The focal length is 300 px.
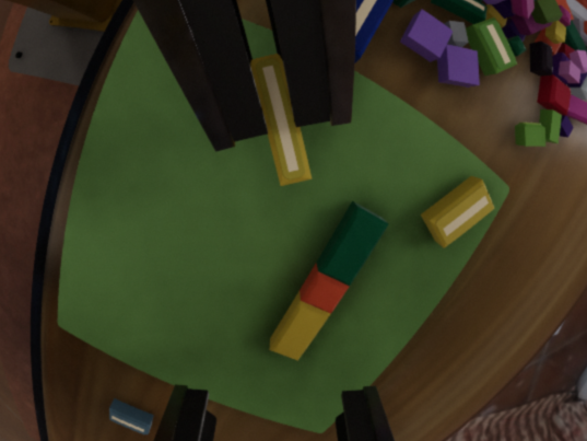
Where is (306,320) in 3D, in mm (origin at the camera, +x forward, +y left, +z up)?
(131, -6, -44)

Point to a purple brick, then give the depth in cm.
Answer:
(423, 37), 10.1 cm

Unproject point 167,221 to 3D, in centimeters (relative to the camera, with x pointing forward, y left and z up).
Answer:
(12.8, 5.6, 0.0)

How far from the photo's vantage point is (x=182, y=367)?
152 millimetres

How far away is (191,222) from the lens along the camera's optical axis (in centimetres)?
12.9

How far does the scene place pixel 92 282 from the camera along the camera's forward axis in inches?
5.35

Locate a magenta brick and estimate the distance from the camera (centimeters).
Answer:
(586, 117), 10.9 centimeters

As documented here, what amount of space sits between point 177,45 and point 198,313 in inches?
5.03

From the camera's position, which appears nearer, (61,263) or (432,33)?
(432,33)

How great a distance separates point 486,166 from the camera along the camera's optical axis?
0.12 m

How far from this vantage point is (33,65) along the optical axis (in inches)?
18.25

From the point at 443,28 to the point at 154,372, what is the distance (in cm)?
23.1

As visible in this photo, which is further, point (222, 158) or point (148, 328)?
point (148, 328)

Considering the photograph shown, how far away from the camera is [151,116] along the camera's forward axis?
11.5cm

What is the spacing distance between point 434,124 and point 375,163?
0.108ft

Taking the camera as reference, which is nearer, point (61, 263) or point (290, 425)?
point (61, 263)

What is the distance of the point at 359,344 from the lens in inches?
5.89

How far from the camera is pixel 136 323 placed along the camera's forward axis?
0.14m

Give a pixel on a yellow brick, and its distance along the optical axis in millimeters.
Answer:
[473, 199], 116 millimeters

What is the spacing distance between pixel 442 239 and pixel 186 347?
140mm
